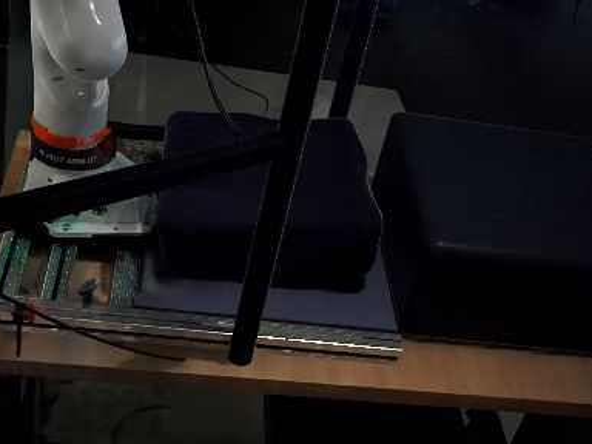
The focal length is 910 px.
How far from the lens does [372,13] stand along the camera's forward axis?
163.7 cm

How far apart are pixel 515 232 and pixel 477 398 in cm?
26.8

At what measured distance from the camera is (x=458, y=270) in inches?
54.77

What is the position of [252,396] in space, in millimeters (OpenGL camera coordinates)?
(-114, -456, -2362)

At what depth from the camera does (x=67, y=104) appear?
4.416 feet

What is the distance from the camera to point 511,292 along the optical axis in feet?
4.67

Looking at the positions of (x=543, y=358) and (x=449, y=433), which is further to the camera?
(x=449, y=433)

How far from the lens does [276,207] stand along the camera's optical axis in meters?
1.19

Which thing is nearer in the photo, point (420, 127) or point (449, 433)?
point (420, 127)

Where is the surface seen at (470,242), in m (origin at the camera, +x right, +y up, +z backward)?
(0.268, -0.032, -1.383)

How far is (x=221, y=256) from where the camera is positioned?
1.42 metres

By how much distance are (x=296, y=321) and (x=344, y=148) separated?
0.34 m

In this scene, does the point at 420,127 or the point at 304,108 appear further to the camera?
the point at 420,127

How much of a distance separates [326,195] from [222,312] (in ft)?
0.83

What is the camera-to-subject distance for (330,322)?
4.671 ft

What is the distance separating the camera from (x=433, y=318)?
144.9cm

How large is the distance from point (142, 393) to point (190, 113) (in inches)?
37.02
